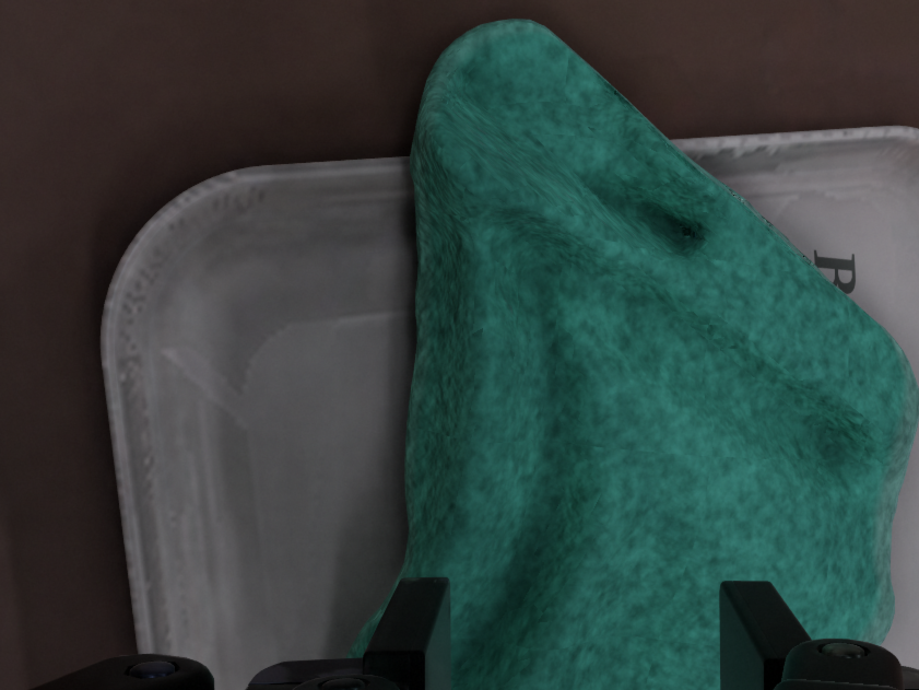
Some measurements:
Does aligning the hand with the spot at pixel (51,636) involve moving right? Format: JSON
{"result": false}

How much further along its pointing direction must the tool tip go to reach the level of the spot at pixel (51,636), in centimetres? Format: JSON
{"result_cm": 7.0}

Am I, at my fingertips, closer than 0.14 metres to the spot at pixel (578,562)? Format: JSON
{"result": true}

